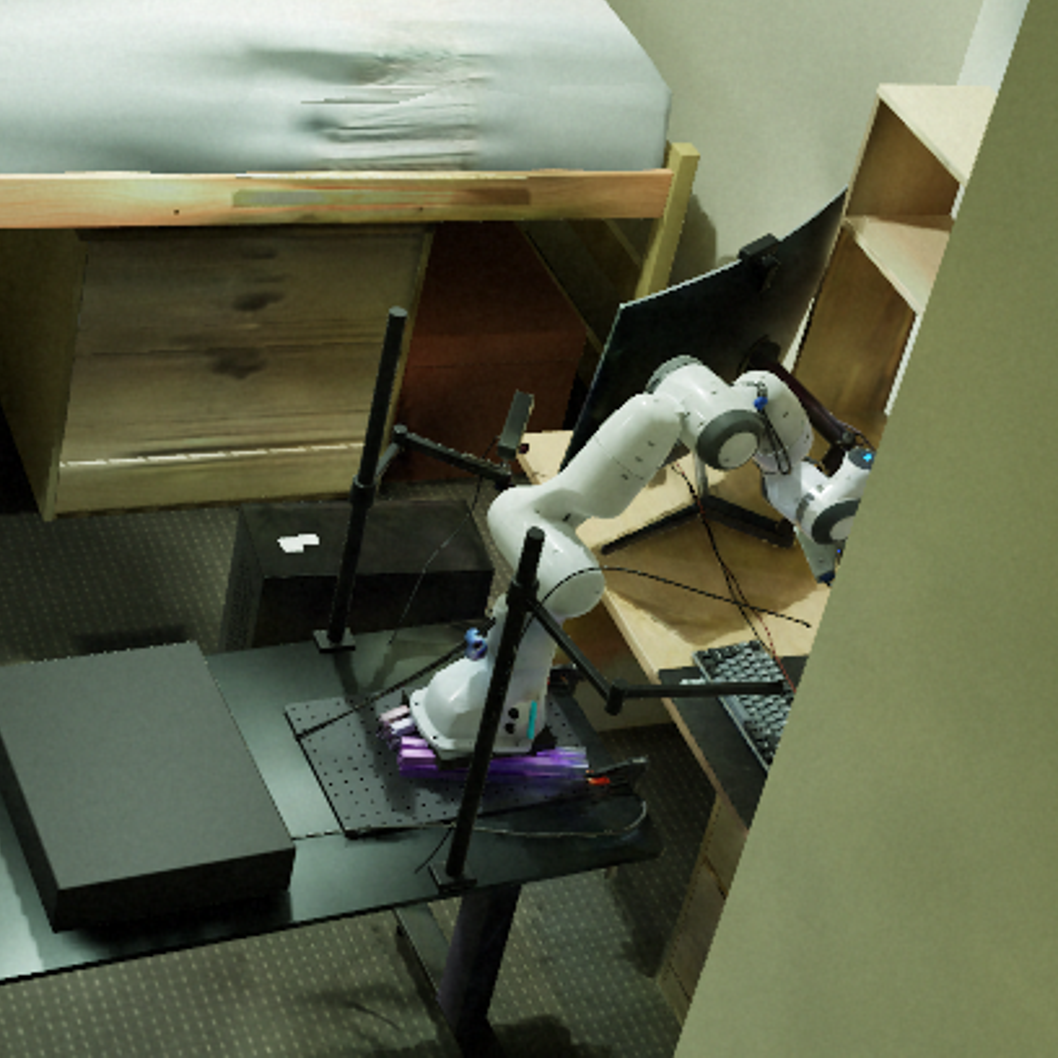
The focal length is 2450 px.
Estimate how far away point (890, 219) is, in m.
4.74
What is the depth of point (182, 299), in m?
5.21
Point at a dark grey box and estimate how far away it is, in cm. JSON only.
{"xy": [112, 812], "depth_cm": 356.7}
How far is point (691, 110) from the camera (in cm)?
586.0
